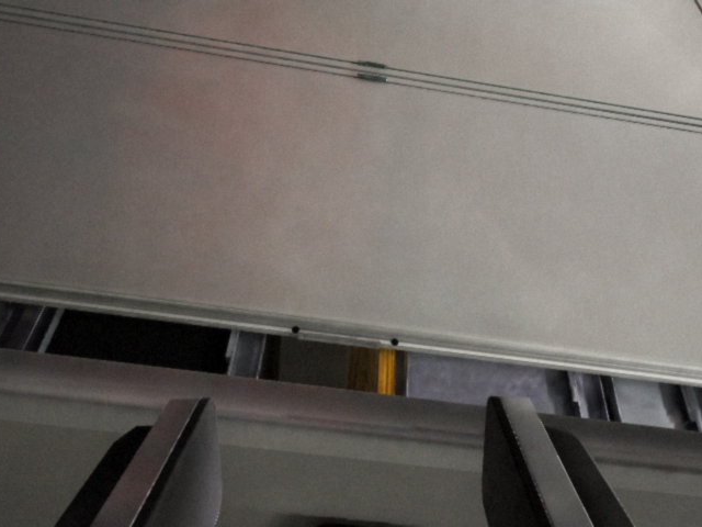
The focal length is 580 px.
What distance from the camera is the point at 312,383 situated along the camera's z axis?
1498 mm

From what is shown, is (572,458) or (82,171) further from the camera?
(82,171)

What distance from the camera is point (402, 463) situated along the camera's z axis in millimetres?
140

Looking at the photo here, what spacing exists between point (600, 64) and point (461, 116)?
18.43 inches

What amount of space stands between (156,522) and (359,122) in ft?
3.683

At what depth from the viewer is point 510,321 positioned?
2.923ft

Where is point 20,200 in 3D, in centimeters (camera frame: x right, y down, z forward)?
(-51.9, -9.9, 92.4)

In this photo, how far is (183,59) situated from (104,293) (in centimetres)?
58.7

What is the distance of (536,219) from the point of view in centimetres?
103.9

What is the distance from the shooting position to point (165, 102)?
43.75 inches

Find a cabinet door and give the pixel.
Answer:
(678, 240)

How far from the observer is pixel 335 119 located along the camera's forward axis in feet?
3.756

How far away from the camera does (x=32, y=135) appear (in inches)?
39.93

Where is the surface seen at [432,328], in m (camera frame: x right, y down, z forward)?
(0.124, 0.099, 0.865)

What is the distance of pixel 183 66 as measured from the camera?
1.188 m

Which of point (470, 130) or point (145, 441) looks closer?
point (145, 441)

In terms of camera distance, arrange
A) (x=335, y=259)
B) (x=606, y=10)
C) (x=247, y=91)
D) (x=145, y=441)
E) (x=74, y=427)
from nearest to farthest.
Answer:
(x=145, y=441)
(x=74, y=427)
(x=335, y=259)
(x=247, y=91)
(x=606, y=10)

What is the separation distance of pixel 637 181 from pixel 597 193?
111 millimetres
